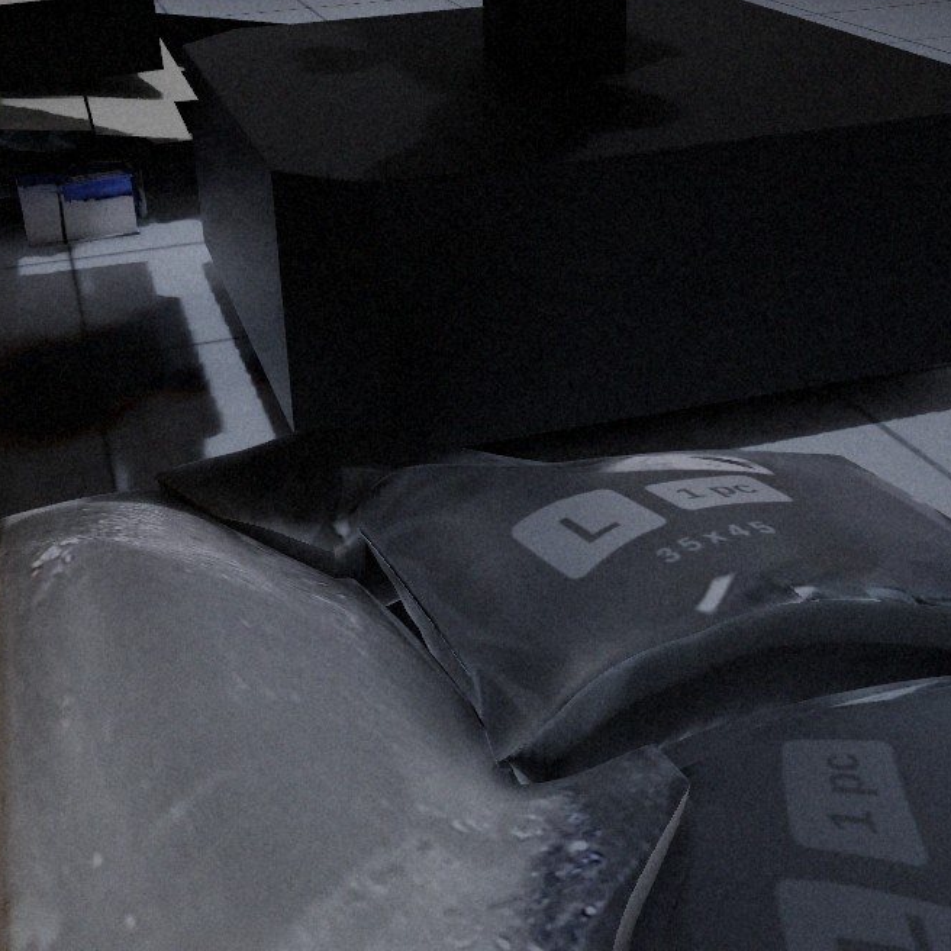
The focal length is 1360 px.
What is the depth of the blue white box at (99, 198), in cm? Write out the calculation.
Physical size ≈ 15.2 cm
Edge pixels: (22, 211), (144, 192)
Apparent size = √((144 - 22)² + (211 - 192)²) = 123 px
Distance = focal length · physical size / apparent size = 1360 · 15.2 / 123 = 168.1 cm
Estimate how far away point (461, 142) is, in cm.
98.9
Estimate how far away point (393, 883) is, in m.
0.573
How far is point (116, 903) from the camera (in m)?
0.536
